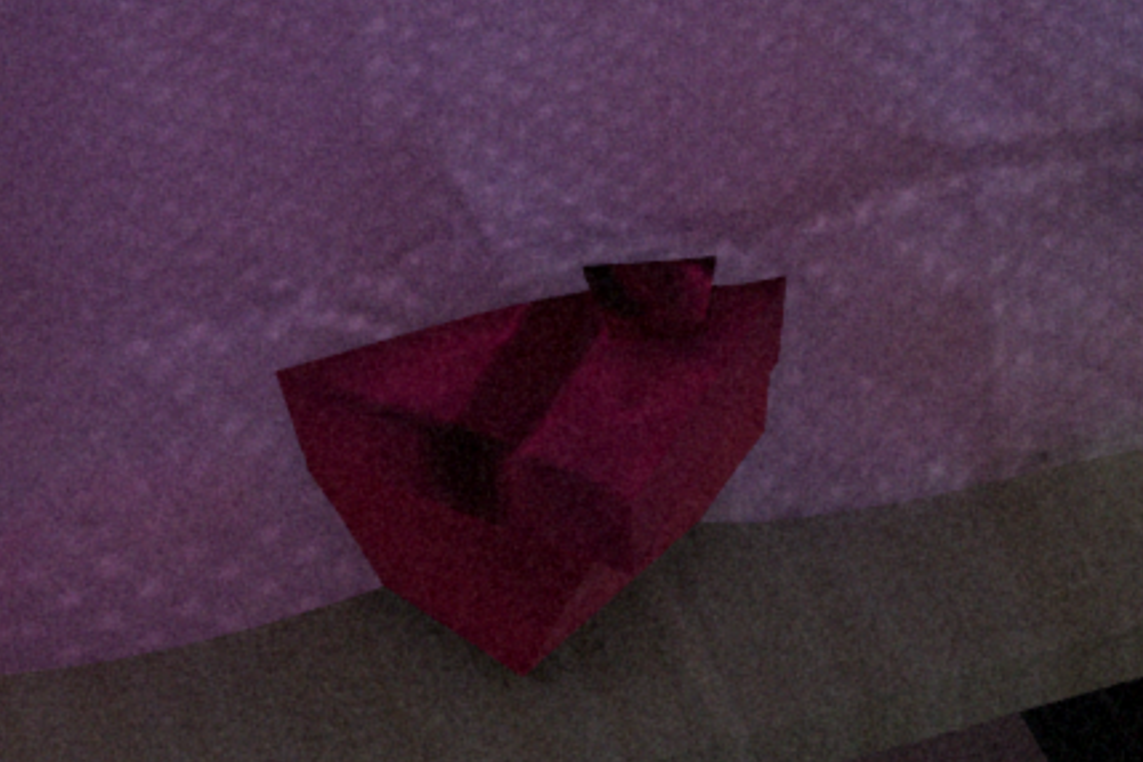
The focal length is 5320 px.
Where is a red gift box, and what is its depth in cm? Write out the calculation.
Position in the image: (504, 419)
Edges: (354, 538), (767, 400)
Apparent size = √((767 - 354)² + (538 - 400)²) = 435 px
True size ≈ 13.1 cm
Distance = focal length × true size / apparent size = 5320 × 13.1 / 435 = 160.2 cm
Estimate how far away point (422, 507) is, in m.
1.570
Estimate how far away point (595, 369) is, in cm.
156.1
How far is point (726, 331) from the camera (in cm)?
157.1
